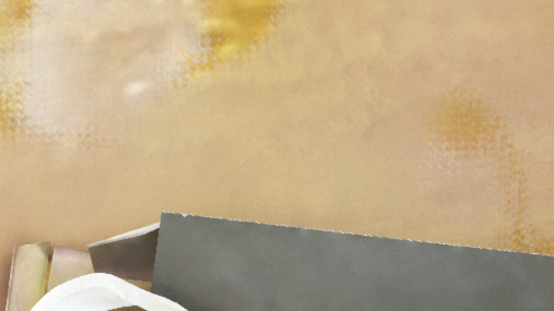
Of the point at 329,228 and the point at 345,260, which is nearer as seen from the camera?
the point at 345,260

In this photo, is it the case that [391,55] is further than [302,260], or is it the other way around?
[391,55]

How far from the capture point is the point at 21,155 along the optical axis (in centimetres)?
48.3

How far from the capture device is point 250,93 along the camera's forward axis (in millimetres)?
495

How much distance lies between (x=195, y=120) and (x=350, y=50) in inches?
2.83

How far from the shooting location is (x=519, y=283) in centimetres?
39.6

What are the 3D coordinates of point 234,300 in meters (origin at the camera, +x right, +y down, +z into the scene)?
(-0.014, 0.047, 0.390)

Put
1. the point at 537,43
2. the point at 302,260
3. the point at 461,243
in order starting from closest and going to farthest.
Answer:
the point at 302,260 < the point at 461,243 < the point at 537,43

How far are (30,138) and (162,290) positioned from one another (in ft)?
0.41

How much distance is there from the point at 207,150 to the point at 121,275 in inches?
2.58

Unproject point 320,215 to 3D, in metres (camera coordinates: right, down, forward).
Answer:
(0.017, 0.024, 0.476)

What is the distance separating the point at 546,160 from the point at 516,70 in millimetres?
42

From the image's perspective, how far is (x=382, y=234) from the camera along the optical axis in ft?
1.55

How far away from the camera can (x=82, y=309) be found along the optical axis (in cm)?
37.2

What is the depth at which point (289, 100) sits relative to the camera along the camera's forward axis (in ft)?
1.62

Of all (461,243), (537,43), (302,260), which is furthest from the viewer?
(537,43)

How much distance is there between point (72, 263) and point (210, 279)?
0.296 ft

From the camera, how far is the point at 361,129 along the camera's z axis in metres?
0.49

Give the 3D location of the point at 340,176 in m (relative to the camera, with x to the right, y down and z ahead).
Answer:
(0.026, 0.008, 0.483)

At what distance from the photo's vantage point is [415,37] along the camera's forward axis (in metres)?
0.51

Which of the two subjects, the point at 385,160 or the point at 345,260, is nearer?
the point at 345,260

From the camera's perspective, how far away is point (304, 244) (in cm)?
39.9

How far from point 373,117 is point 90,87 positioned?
11.6 centimetres
